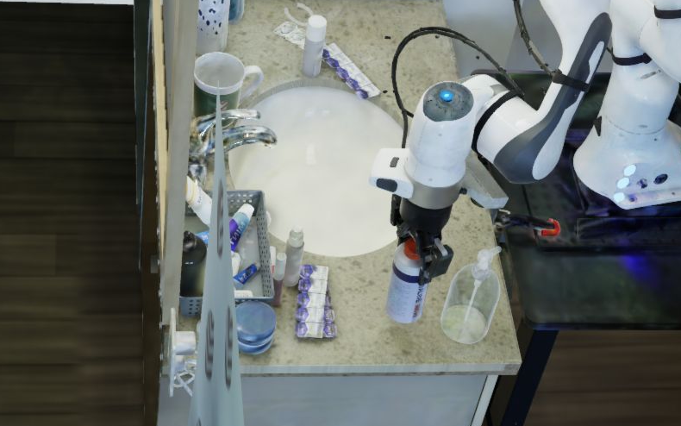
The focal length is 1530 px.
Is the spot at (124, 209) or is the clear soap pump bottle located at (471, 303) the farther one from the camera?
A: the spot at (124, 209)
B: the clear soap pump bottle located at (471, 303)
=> A
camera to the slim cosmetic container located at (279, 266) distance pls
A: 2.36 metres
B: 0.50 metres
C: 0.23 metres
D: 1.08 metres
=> A
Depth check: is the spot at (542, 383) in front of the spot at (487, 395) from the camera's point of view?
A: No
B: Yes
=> A
